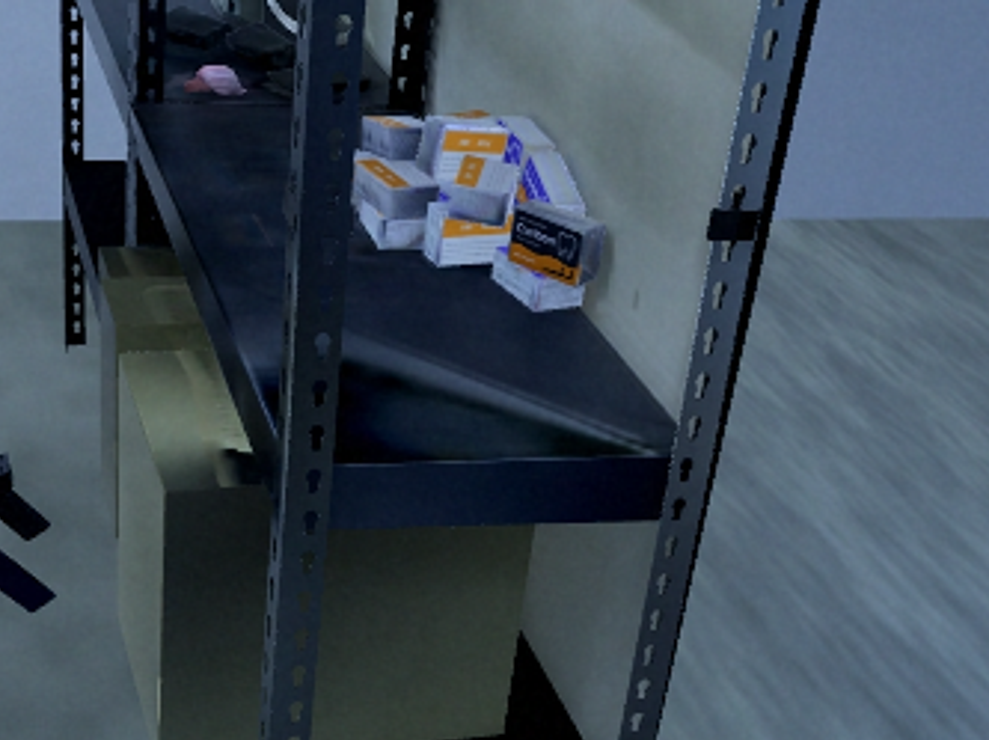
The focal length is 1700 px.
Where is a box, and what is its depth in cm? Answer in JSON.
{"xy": [449, 150], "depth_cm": 170.8}
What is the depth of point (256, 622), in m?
1.552
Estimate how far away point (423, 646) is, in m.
1.629
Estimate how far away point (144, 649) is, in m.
1.641
